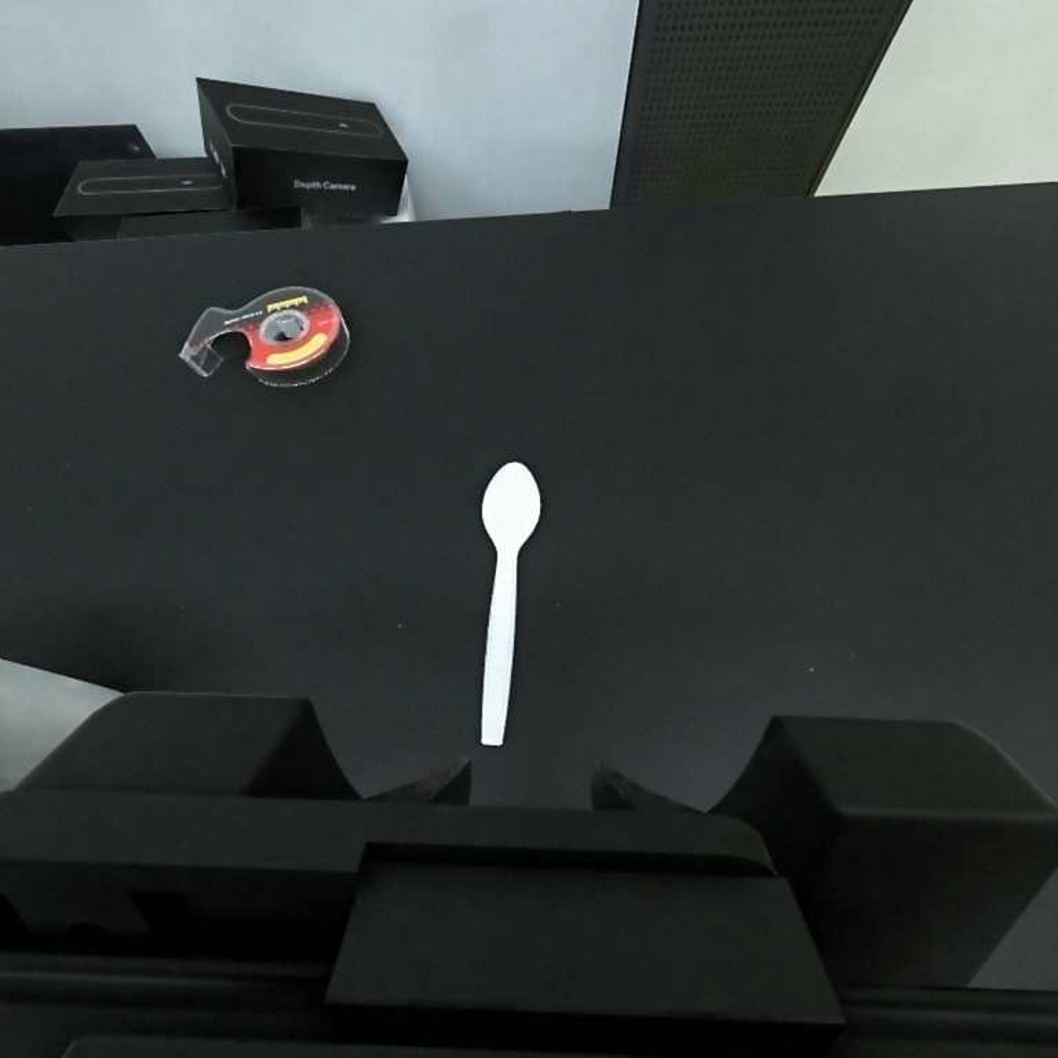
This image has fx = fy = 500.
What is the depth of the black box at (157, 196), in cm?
56.3
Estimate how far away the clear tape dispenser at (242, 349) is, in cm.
28.5
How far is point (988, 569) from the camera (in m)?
0.257
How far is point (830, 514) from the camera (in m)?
0.270
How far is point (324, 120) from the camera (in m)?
0.585
